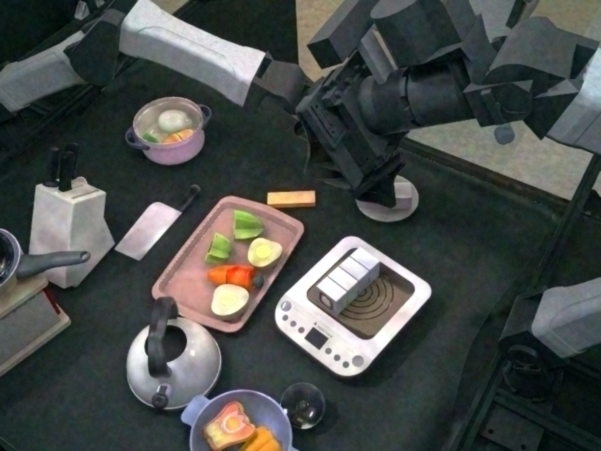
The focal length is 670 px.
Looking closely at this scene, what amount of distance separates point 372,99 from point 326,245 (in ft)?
1.39

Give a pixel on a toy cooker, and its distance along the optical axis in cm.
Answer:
[316, 335], 87.5 cm

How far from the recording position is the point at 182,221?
104.1 centimetres

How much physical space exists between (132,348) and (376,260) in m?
0.34

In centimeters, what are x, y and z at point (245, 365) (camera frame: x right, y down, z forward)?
(-7.3, 18.5, 88.3)

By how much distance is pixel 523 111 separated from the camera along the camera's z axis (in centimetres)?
51.0

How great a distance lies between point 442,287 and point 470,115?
432 millimetres

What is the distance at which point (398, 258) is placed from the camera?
981mm

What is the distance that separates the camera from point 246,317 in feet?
2.99

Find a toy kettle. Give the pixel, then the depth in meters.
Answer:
[192,367], 0.822 meters

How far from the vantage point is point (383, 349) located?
0.86 metres

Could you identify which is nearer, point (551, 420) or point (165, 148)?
point (551, 420)

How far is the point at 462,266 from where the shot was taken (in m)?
0.97

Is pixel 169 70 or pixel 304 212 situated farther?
pixel 169 70

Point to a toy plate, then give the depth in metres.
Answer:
(397, 213), 1.028 metres

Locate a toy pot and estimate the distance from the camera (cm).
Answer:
(179, 149), 108.7 cm

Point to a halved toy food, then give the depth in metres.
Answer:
[265, 255], 0.952 metres

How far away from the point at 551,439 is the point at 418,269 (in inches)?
11.24

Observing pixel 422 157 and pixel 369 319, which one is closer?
pixel 369 319

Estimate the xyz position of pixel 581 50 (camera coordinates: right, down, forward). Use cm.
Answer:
(21.8, -13.6, 51.6)

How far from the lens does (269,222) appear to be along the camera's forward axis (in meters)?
1.03

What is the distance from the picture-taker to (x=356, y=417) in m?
0.83
